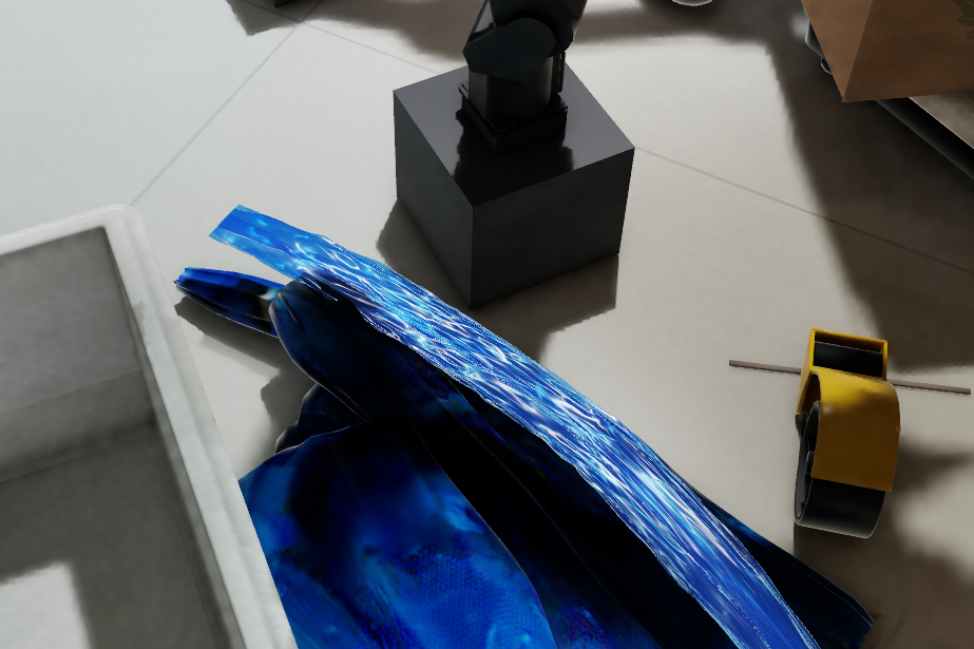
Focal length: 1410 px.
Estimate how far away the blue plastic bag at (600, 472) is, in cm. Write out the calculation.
Physical size ≈ 49.2 cm
Edges: (270, 216), (814, 639)
Size in the image = √((814 - 270)² + (639 - 216)²) = 689 px
Distance = focal length × physical size / size in the image = 1410 × 49.2 / 689 = 100.7 cm
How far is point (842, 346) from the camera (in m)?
1.054
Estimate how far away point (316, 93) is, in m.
1.307
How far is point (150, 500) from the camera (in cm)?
100.1
